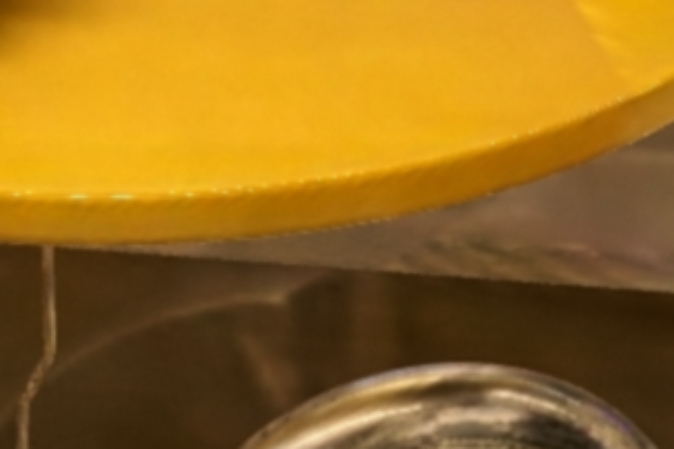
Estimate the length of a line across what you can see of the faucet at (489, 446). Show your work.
Physical size ≈ 7.1 cm
Opposite edges: (238, 446), (655, 446)
Apparent size = 655 − 238 = 417 px
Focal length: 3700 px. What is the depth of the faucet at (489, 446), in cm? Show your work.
Depth = focal length × physical size / apparent size = 3700 × 7.1 / 417 = 63.0 cm
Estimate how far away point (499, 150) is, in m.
0.570
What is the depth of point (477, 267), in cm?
71.2
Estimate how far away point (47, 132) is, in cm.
57.5
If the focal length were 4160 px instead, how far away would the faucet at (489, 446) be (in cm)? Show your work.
Depth = focal length × physical size / apparent size = 4160 × 7.1 / 417 = 70.8 cm
